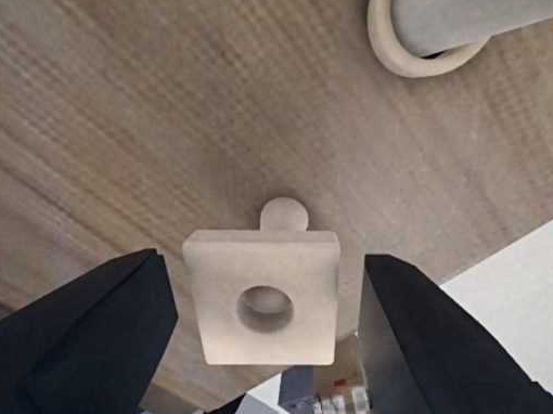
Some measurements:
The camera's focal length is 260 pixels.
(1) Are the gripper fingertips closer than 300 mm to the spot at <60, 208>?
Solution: yes
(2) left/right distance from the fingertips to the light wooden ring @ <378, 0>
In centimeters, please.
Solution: right by 3.4 cm
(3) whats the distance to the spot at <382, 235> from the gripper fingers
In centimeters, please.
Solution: 8.6 cm
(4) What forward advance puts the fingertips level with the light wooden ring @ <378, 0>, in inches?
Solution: 1.7 in
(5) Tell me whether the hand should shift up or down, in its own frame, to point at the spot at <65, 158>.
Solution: up
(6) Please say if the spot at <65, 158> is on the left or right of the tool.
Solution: left
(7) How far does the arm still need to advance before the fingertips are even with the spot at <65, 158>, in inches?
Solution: 2.7 in
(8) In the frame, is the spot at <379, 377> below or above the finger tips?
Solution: below
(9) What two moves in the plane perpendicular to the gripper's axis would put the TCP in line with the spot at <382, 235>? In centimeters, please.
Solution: right by 5.2 cm, down by 1.4 cm
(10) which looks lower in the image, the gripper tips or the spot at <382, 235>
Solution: the gripper tips
